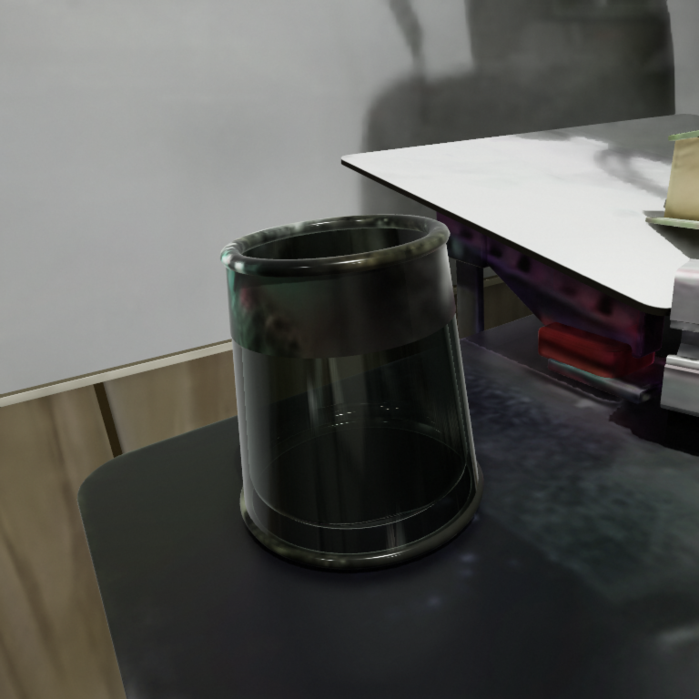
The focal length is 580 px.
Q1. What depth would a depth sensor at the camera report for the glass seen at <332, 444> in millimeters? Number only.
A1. 123

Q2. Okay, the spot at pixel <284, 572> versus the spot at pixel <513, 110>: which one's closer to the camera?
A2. spot at pixel <284, 572>

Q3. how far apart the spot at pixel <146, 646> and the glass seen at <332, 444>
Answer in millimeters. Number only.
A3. 56

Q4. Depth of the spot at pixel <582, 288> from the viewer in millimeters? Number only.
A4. 204

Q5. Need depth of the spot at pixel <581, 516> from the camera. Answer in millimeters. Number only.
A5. 141

